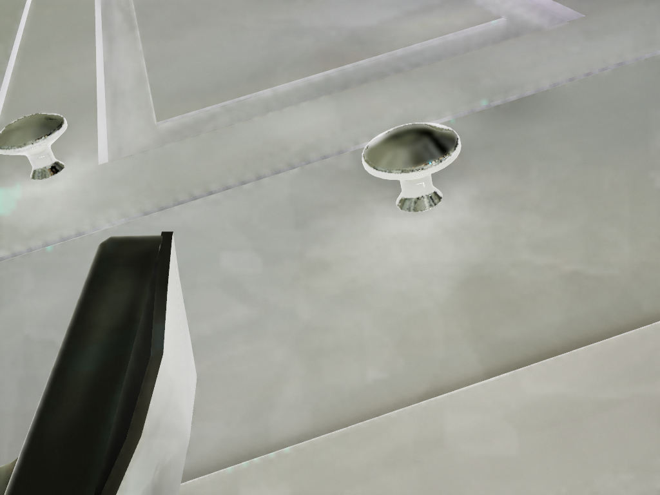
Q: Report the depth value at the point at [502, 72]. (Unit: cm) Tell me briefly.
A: The point at [502, 72] has a depth from the camera of 33 centimeters.
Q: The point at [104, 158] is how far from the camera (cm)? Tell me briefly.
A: The depth of the point at [104, 158] is 35 centimeters.
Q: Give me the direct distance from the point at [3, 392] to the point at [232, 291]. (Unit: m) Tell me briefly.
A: A string stretched from the point at [3, 392] to the point at [232, 291] would measure 0.07 meters.
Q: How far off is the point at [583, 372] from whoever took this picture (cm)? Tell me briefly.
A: The estimated depth of the point at [583, 372] from the camera is 16 centimeters.
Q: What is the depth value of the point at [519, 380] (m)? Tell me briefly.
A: In camera coordinates, the point at [519, 380] has a depth of 0.16 meters.
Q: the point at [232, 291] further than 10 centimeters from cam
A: yes
